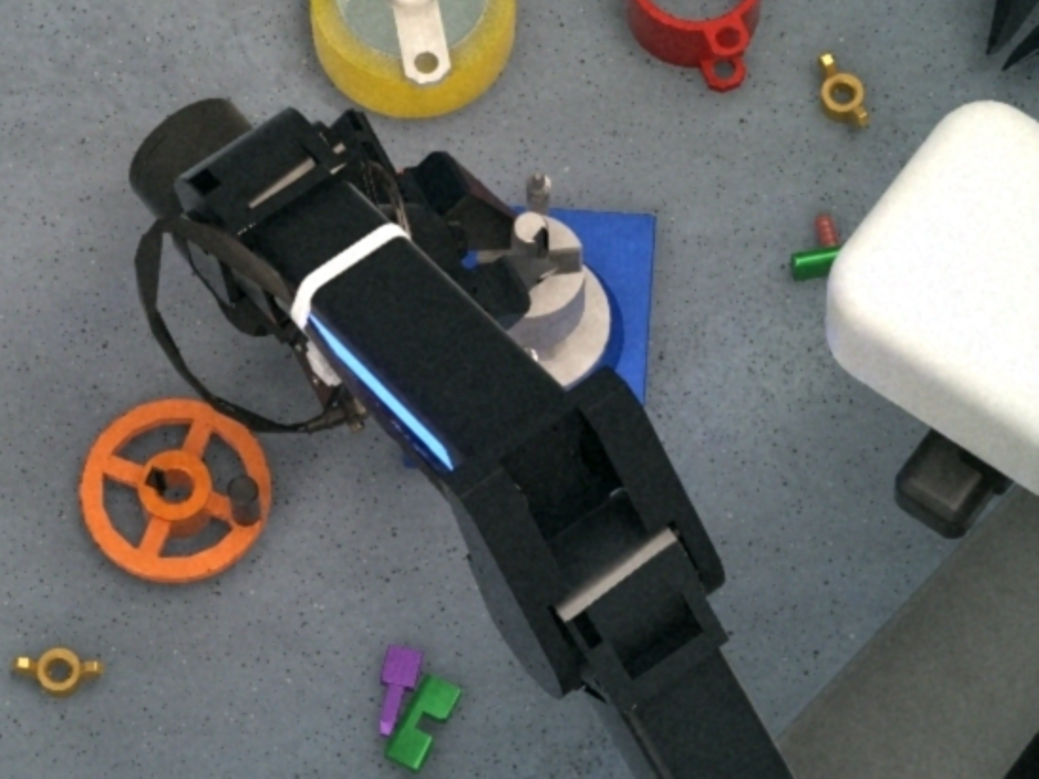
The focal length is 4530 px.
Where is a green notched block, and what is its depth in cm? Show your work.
Location: (400, 751)
Edges: (398, 765), (444, 682)
Apparent size = √((444 - 398)² + (765 - 682)²) = 95 px
Physical size ≈ 4.8 cm
Depth = focal length · physical size / apparent size = 4530 · 4.8 / 95 = 228.9 cm
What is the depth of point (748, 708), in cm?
188.4
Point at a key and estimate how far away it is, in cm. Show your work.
Location: (407, 664)
Edges: (384, 737), (406, 647)
Apparent size = √((406 - 384)² + (737 - 647)²) = 93 px
Physical size ≈ 4.7 cm
Depth = focal length · physical size / apparent size = 4530 · 4.7 / 93 = 228.9 cm
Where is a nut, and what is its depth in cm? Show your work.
Location: (61, 655)
Edges: (17, 673), (102, 673)
Apparent size = 102 - 17 = 85 px
Physical size ≈ 4.4 cm
Depth = focal length · physical size / apparent size = 4530 · 4.4 / 85 = 234.5 cm
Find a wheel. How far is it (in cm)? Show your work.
Location: (252, 509)
Edges: (79, 490), (270, 490)
Apparent size = 270 - 79 = 191 px
Physical size ≈ 9.6 cm
Depth = focal length · physical size / apparent size = 4530 · 9.6 / 191 = 227.7 cm
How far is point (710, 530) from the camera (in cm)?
229.5
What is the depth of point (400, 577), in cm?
229.2
